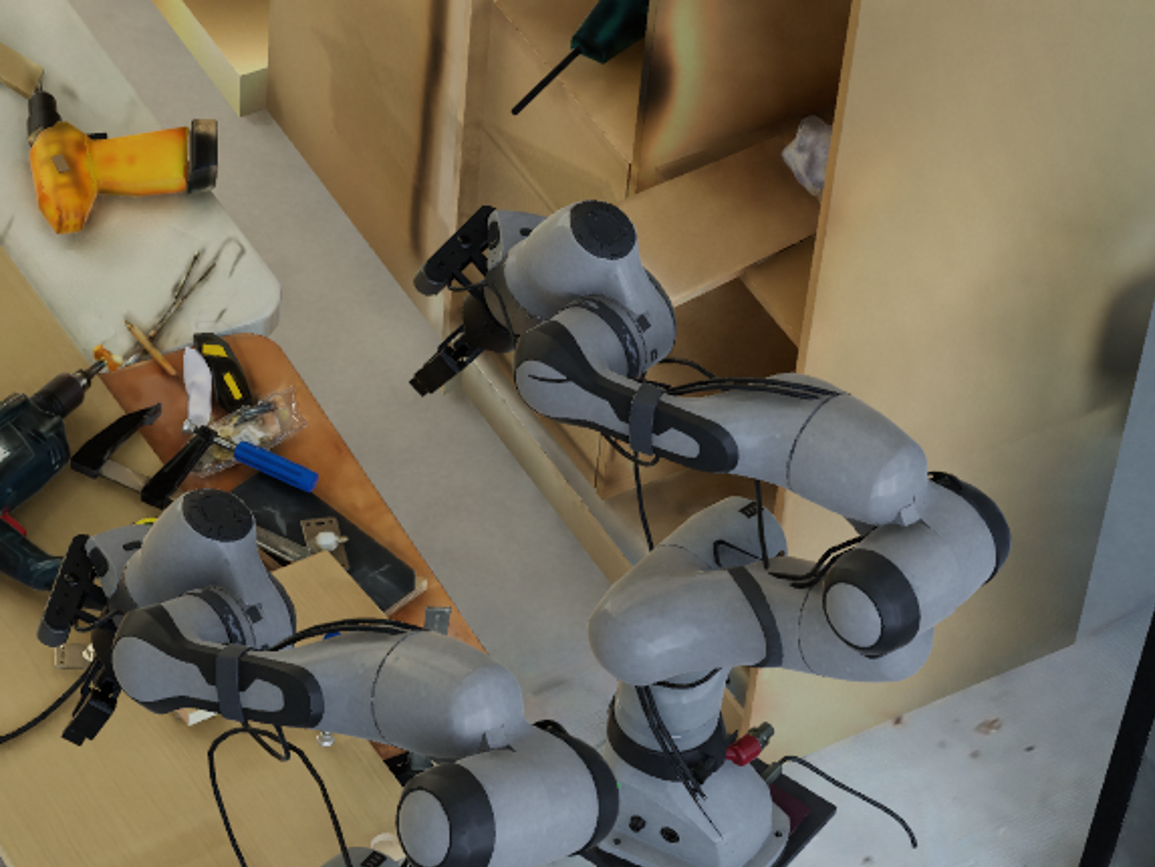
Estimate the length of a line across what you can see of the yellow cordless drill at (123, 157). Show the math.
Physical size: about 22.1 cm
Opposite edges: (30, 157), (217, 157)
Size in pixels = 217 - 30 = 187 px
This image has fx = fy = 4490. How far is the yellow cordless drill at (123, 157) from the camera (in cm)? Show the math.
Depth = focal length * physical size / size in pixels = 4490 * 22.1 / 187 = 530.6 cm
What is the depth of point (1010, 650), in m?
6.059
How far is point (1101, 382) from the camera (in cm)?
572.2
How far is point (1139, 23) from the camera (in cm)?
523.3
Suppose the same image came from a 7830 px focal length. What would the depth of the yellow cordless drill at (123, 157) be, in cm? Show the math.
Depth = focal length * physical size / size in pixels = 7830 * 22.1 / 187 = 925.4 cm
